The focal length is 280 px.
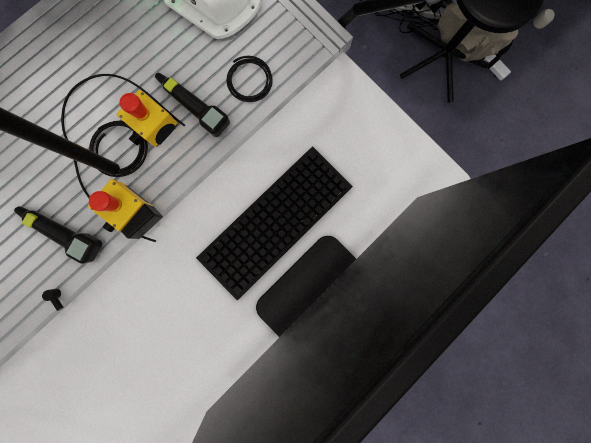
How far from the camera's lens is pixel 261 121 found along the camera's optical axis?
2.056 ft

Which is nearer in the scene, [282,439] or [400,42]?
[282,439]

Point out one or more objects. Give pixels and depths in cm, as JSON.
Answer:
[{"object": "monitor", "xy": [351, 316], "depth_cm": 31.8}, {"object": "keyboard", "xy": [227, 253], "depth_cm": 60.9}]

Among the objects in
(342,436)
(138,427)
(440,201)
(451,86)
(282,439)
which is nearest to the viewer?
(342,436)

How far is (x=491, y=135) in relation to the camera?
1460 millimetres

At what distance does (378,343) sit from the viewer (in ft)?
0.75

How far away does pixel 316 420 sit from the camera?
0.694 ft

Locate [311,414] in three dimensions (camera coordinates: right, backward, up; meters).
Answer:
(0.013, -0.224, -0.153)

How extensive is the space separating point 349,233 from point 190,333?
0.41 meters

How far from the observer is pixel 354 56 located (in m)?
1.46

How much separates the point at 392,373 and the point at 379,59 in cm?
163.1

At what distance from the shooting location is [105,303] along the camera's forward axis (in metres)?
0.61

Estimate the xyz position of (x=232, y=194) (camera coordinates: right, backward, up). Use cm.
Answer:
(-14.3, -63.8, 6.1)

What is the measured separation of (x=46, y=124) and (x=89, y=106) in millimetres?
98

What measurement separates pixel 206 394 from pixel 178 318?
0.17m

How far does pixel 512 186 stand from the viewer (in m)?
0.27

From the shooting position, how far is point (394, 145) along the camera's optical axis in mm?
660

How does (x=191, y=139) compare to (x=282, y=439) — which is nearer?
(x=282, y=439)
